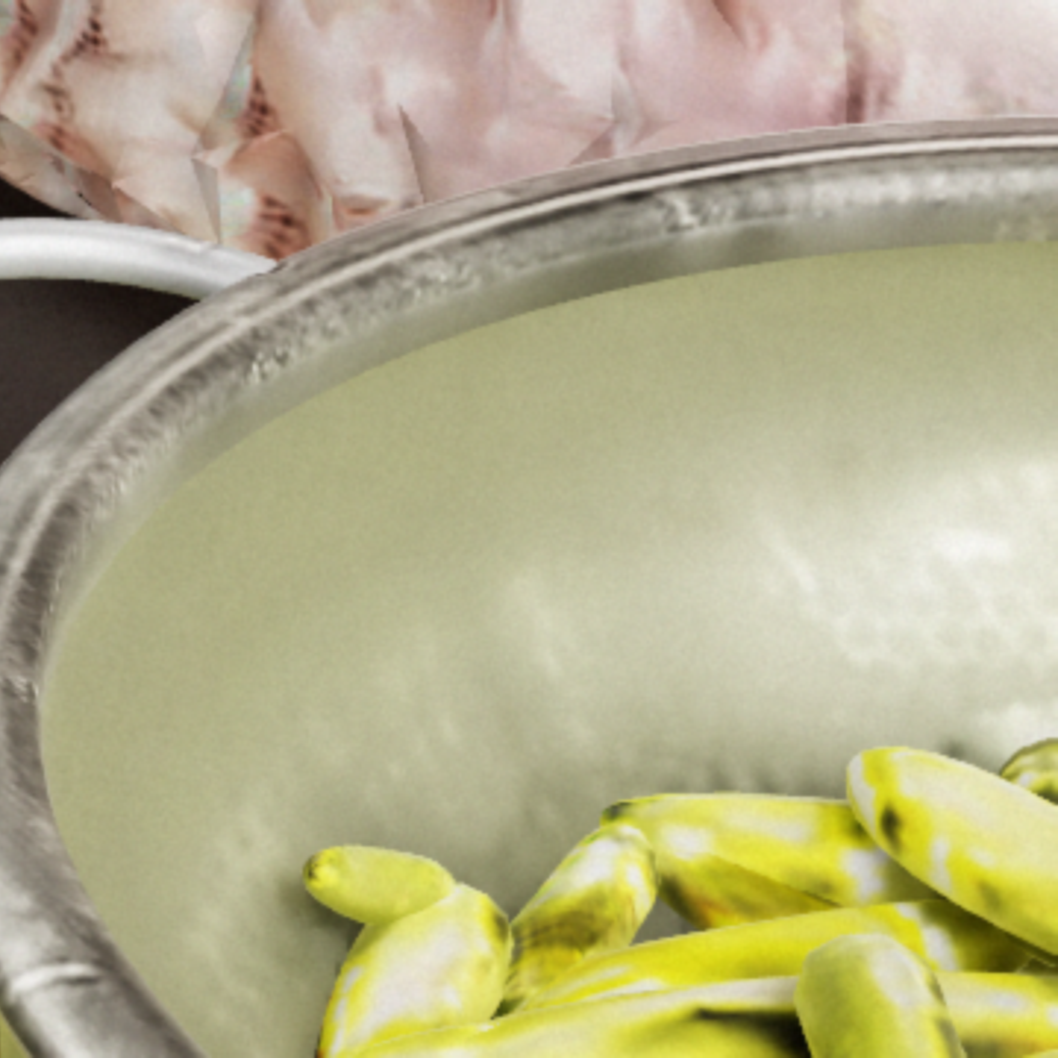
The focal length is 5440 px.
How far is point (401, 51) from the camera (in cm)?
61.1
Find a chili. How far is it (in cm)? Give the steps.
Location: (900, 806)
Opposite edges: (937, 889), (994, 776)
Size in pixels = √((994 − 937)² + (889 − 776)²) = 127 px
True size ≈ 1.2 cm
Distance = focal length × true size / size in pixels = 5440 × 1.2 / 127 = 51.4 cm
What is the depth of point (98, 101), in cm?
64.6
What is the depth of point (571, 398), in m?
0.522
